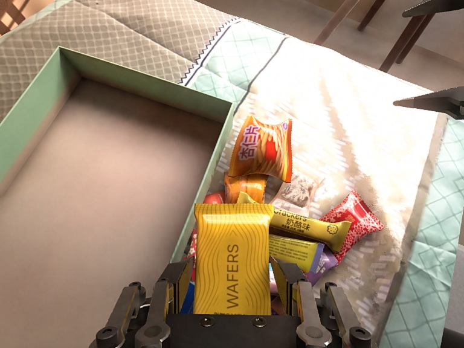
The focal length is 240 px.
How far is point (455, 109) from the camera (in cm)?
15.9
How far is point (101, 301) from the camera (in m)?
0.250
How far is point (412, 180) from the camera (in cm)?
30.8
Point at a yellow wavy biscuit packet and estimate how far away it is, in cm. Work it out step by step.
Position in the image: (238, 232)
Opposite edges: (195, 259), (268, 259)
Size in pixels = 268 − 195 = 73 px
Real size ≈ 5.4 cm
Depth = focal length × real size / size in pixels = 240 × 5.4 / 73 = 17.8 cm
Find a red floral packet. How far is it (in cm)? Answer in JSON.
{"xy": [354, 203], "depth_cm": 28.3}
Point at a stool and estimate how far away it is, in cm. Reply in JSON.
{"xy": [418, 22], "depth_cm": 64.1}
